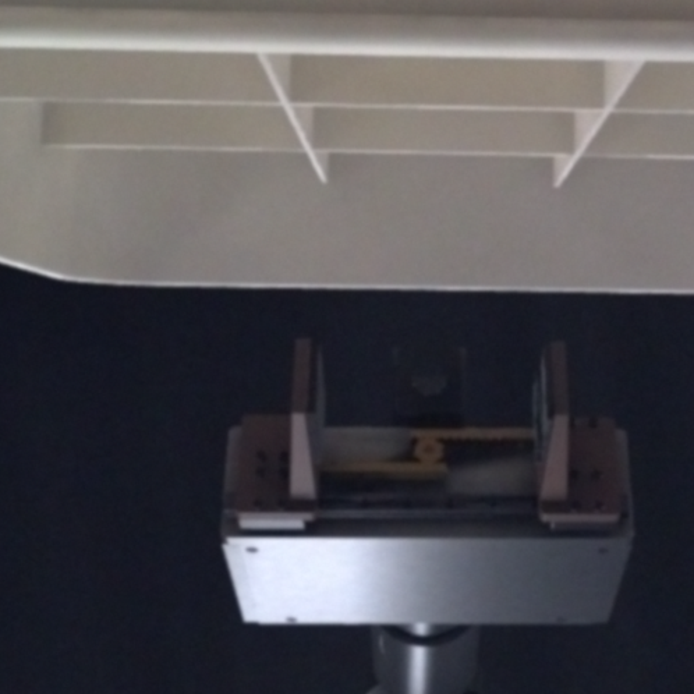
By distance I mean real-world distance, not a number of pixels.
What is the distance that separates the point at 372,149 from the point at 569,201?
0.253ft

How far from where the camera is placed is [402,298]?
4.696 feet

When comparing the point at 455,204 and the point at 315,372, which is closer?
the point at 455,204

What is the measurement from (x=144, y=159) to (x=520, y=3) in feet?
0.978

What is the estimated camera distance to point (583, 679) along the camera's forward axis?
1395 mm

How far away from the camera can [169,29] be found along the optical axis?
0.114m

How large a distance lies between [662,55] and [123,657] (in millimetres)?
1380

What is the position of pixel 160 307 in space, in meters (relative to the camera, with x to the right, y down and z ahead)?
(-0.183, -0.039, 1.468)

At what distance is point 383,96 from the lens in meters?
0.289

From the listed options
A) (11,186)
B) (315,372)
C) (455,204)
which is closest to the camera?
(11,186)

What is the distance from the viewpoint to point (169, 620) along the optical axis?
1.463m

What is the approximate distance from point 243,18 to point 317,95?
0.177 meters

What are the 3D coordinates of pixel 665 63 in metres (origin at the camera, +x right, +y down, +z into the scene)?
(0.063, -0.056, 0.286)

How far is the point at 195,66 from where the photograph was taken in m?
0.291

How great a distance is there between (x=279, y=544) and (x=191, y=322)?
0.953m

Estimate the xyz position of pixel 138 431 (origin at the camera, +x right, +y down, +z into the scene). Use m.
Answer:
(-0.205, 0.083, 1.469)

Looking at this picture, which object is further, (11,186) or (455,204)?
(455,204)

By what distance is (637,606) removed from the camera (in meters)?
1.355

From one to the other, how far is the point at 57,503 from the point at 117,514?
0.058 m

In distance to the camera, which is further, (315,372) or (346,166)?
(315,372)

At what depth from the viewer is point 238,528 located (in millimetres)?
512

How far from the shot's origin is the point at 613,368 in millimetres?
1371

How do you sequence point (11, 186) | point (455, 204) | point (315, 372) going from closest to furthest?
point (11, 186)
point (455, 204)
point (315, 372)
